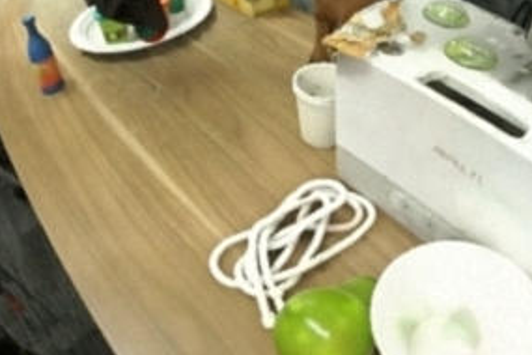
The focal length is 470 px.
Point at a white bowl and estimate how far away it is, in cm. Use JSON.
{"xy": [465, 350], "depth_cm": 32.7}
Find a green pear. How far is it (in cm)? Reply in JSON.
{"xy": [338, 331], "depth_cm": 27.5}
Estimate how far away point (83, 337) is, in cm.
144.1
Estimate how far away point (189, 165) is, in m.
0.449
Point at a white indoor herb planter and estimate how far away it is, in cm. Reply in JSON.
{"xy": [448, 154], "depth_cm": 30.6}
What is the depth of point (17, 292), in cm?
153.3
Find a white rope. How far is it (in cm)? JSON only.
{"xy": [327, 191], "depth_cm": 42.4}
